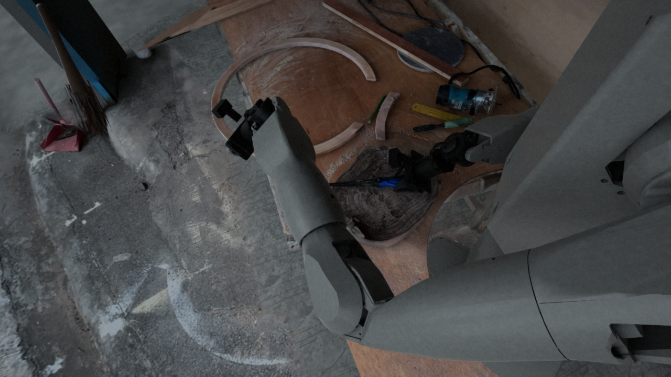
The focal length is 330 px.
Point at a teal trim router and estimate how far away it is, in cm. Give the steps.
Position in the image: (455, 96)
Edges: (435, 100), (495, 100)
Size in pixels = 495 - 435 = 60 px
Physical size ≈ 18.5 cm
Distance from the camera = focal length × physical size / size in pixels = 330 × 18.5 / 60 = 101.8 cm
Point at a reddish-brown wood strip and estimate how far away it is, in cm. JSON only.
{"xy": [382, 32], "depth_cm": 132.9}
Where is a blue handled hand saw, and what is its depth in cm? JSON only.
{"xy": [381, 180], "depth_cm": 88.9}
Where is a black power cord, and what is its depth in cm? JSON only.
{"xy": [498, 68], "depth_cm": 102.2}
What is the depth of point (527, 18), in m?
1.669
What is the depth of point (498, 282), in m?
0.347
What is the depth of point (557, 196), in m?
0.461
